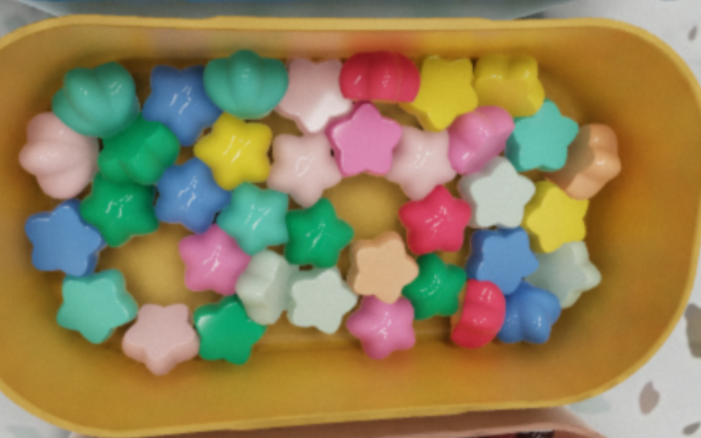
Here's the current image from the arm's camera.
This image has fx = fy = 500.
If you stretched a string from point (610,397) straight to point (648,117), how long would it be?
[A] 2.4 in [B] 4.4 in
[B]
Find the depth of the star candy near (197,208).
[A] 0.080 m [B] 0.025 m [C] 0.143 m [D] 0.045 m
[C]
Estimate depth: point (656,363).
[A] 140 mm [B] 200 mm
[B]
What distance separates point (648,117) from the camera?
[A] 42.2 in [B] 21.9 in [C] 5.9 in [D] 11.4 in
[C]
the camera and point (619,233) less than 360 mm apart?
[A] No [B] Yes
[B]
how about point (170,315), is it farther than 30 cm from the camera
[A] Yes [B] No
[B]
